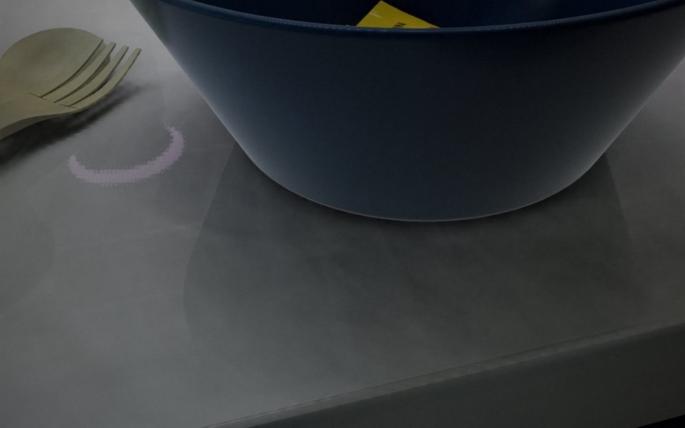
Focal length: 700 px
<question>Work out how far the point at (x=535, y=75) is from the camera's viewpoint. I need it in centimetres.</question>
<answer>13.6 centimeters</answer>
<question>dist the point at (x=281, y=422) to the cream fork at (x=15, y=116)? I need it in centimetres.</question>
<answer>14.0 centimeters</answer>
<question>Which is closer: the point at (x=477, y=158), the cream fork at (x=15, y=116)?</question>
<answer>the point at (x=477, y=158)</answer>
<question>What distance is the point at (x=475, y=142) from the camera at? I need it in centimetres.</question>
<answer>15.4 centimeters</answer>
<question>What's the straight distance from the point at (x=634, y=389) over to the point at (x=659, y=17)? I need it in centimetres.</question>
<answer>8.9 centimeters</answer>
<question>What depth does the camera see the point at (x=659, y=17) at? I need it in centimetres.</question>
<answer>13.2 centimeters</answer>
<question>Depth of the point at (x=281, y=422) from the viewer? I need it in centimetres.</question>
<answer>14.3 centimeters</answer>
